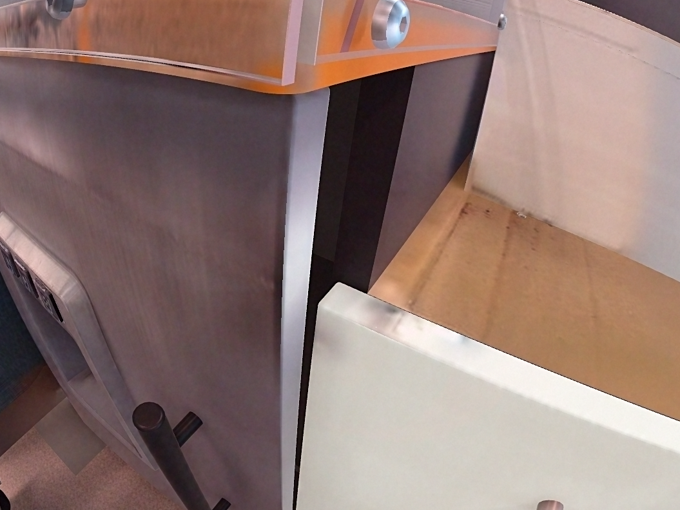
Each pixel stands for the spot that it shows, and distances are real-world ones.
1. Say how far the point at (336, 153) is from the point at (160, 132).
10.4 inches
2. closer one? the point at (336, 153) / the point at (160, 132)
The point at (160, 132)
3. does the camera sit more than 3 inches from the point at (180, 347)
Yes
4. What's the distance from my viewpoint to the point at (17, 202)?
6.2 inches
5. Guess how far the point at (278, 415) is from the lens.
4.5 inches
